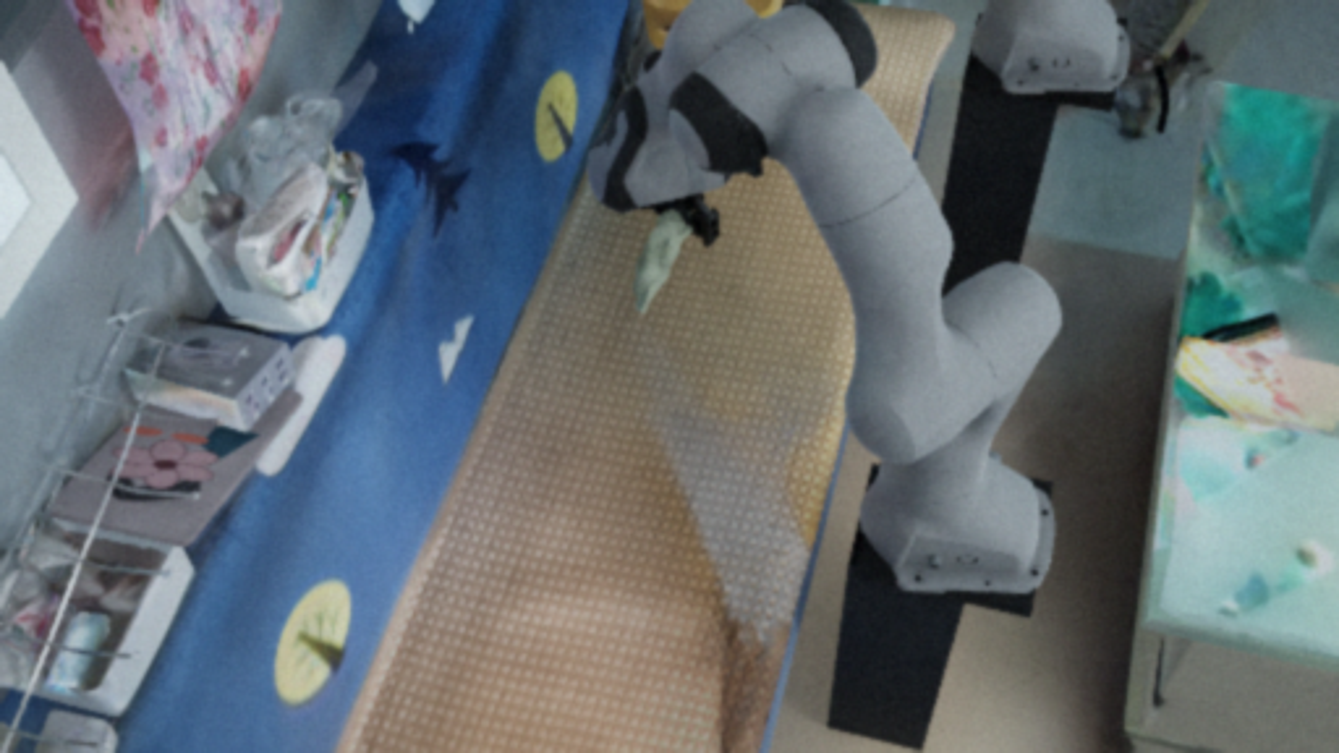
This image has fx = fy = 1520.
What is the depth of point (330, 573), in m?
1.712
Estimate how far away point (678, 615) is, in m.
1.904
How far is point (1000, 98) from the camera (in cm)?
220.3
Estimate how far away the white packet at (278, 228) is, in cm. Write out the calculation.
True size ≈ 13.0 cm
Opposite edges: (265, 294), (291, 172)
Apparent size = sqrt((291 - 265)^2 + (294 - 172)^2) = 125 px
Depth = focal length * true size / apparent size = 1520 * 13.0 / 125 = 158.1 cm
